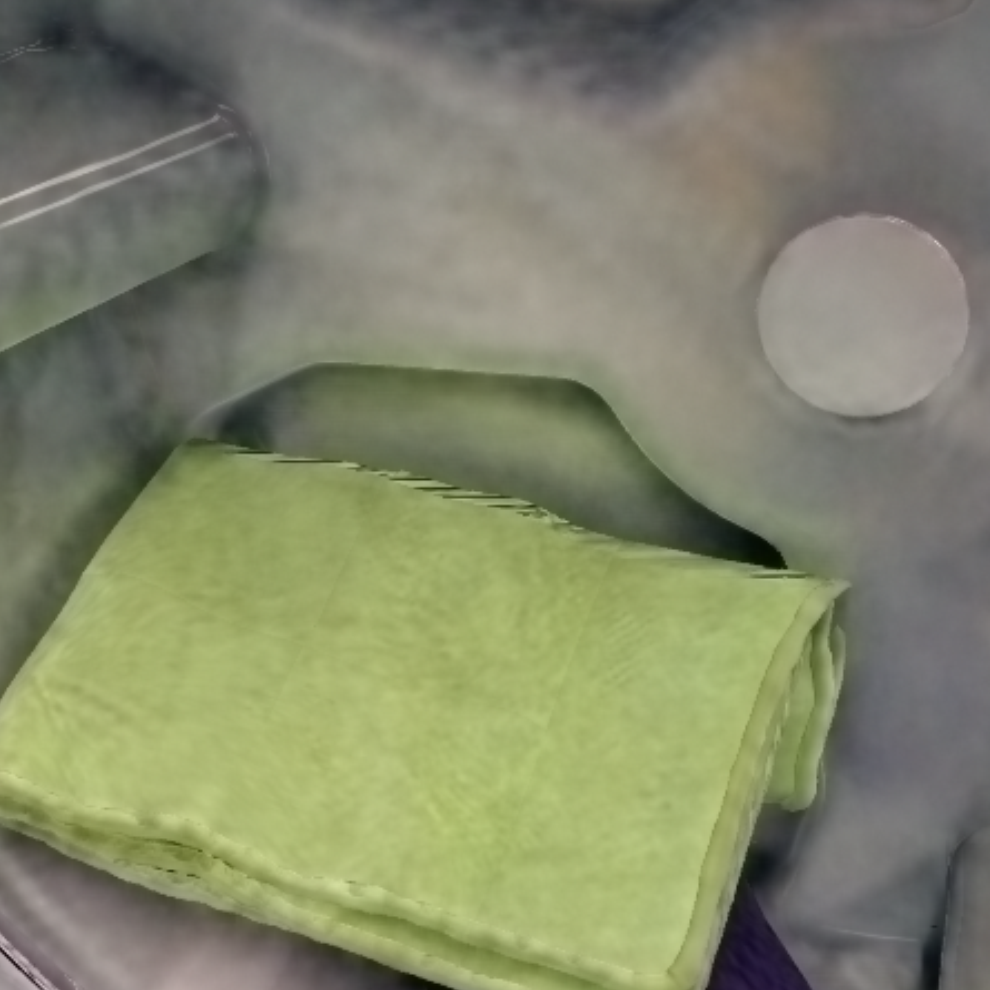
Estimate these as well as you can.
- Could you estimate how far the green towel at 468,715 is from the camera? In cm, please. No need to be exact.
- 18 cm
- Judging by the image, how wide do you think the green towel at 468,715 is? In cm, please. No need to be exact.
- 7 cm
